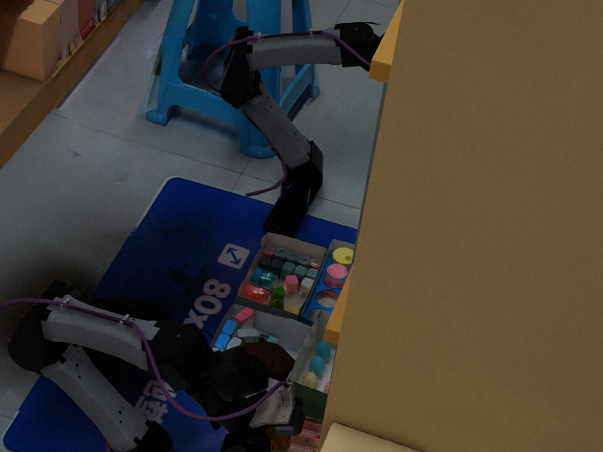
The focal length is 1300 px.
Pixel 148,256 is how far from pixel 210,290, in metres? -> 0.15 m.
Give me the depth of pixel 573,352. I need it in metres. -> 1.07 m.
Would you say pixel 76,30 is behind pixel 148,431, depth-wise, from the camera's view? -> Yes.
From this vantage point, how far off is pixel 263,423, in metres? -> 1.95 m.
